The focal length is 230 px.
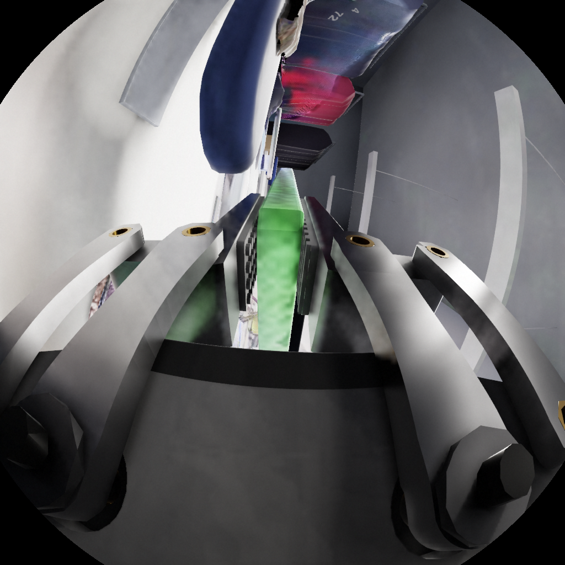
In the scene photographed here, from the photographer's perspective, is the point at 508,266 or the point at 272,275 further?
the point at 508,266

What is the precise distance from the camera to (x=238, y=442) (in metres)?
0.016

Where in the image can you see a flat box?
[286,199]

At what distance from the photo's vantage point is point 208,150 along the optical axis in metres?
0.164

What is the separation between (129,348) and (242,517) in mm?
18

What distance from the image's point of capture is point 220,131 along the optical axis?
5.76 inches

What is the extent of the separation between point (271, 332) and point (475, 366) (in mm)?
1036

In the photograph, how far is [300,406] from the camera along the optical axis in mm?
20

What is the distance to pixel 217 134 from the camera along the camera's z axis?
5.84 inches

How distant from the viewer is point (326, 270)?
0.043m

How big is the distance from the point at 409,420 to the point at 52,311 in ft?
0.150

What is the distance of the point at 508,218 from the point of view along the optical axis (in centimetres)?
55.0

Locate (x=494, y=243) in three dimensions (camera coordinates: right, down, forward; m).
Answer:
(0.851, -0.158, 0.635)

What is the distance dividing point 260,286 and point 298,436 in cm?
6.3

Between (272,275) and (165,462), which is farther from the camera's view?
(272,275)

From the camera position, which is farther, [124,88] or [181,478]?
[124,88]

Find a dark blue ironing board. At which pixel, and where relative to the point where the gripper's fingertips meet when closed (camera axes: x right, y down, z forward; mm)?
[234, 102], offset (-35, -103, 28)

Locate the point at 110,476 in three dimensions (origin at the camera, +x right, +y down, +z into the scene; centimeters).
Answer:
(-1.4, 1.6, 1.0)

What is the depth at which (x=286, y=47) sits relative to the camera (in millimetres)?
175
